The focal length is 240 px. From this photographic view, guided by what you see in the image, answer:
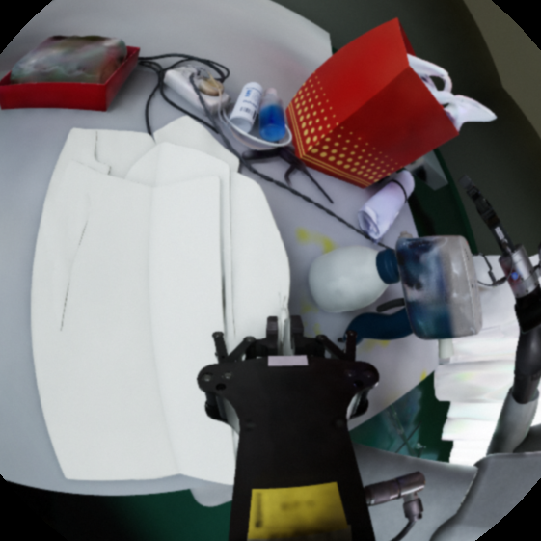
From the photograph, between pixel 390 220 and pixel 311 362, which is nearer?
pixel 311 362

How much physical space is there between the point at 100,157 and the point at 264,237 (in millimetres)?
230

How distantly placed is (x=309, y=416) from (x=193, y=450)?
167 millimetres

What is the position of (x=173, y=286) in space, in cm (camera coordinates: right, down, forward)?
(-8.8, 1.5, 20.0)

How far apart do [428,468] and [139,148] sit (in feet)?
1.861

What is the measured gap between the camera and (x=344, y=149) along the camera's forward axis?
1.164 ft

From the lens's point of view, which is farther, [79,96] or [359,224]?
[359,224]

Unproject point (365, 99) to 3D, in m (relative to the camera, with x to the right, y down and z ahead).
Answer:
(0.131, -0.233, 0.246)

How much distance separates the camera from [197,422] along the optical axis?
175 millimetres

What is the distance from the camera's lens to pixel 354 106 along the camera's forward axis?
266mm

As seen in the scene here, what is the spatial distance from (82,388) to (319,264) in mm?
316

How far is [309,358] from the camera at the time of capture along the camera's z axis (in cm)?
11.9

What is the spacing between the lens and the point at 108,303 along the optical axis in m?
0.186

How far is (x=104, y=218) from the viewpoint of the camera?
0.199m

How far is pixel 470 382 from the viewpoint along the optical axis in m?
0.442

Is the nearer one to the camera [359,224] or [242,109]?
[242,109]

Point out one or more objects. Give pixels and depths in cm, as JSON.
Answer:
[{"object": "plastic bag", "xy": [99, 59], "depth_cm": 17.0}, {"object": "red gift bag", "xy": [345, 118], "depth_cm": 28.3}, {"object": "white roll", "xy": [380, 212], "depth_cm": 41.5}, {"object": "red tray box", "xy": [93, 92], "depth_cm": 18.7}, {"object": "handheld appliance", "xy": [440, 259], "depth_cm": 18.6}]

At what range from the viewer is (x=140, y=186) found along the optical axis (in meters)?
0.224
